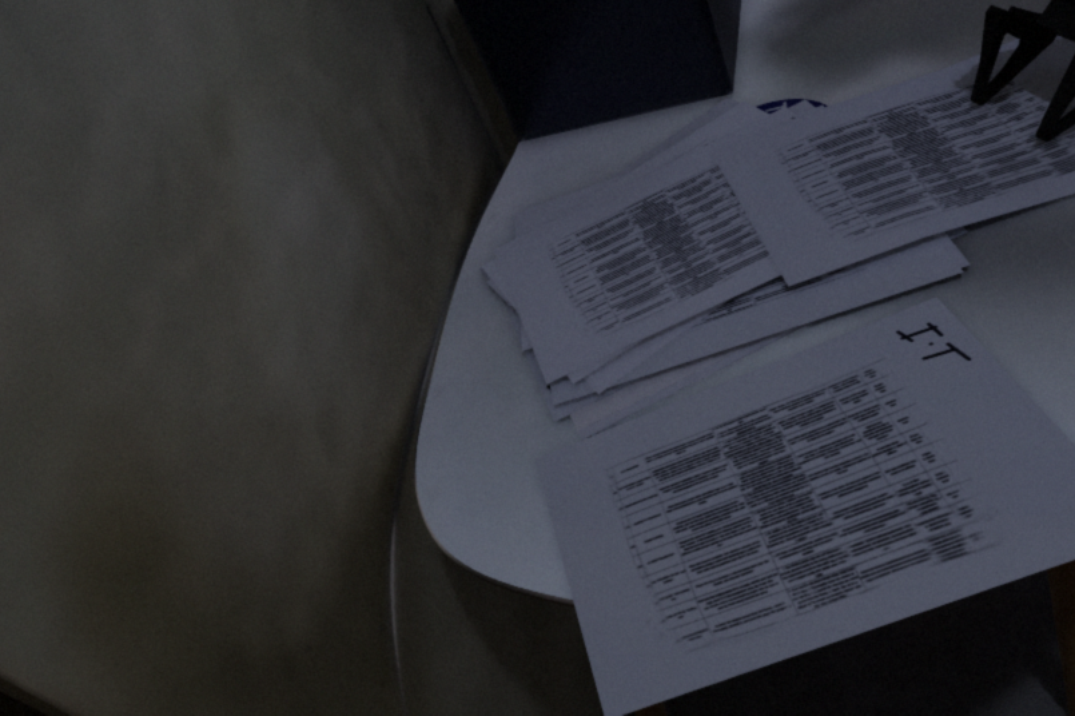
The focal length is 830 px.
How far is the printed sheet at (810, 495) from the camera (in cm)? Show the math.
Actual span ≈ 33.0 cm
Edge pixels: (567, 579), (1046, 414)
Span in pixels = √((1046 - 567)² + (579 - 414)²) = 507 px
Depth = focal length × actual span / span in pixels = 830 × 33.0 / 507 = 54.0 cm
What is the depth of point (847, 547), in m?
0.529
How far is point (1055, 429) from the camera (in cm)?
52.5
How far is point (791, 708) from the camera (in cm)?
115.4
